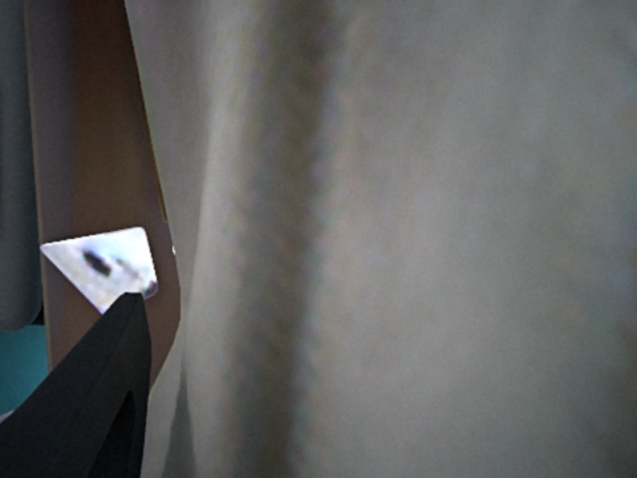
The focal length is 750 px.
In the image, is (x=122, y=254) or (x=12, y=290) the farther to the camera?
(x=12, y=290)

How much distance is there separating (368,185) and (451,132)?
0.014m

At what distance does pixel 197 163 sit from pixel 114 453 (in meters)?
0.047

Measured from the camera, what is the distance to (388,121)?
3.38 inches

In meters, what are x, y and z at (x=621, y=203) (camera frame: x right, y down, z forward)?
(0.025, -0.003, 0.064)

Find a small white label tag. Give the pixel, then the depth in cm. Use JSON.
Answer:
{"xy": [117, 274], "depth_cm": 30.3}

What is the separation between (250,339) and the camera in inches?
3.64

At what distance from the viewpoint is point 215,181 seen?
98mm

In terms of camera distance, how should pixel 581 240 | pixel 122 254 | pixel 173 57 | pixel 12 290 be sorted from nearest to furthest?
pixel 581 240 < pixel 173 57 < pixel 122 254 < pixel 12 290

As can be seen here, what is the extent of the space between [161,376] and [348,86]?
0.083 meters

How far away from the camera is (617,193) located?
0.064m

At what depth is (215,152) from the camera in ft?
0.325

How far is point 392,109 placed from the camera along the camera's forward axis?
85 mm

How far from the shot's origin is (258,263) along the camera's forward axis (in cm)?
9.2

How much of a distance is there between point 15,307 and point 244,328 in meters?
0.982

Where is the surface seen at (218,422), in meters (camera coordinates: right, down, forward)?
(-0.013, 0.024, 0.096)

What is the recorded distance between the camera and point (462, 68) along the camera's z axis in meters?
0.076

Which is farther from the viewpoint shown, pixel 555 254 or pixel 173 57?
pixel 173 57
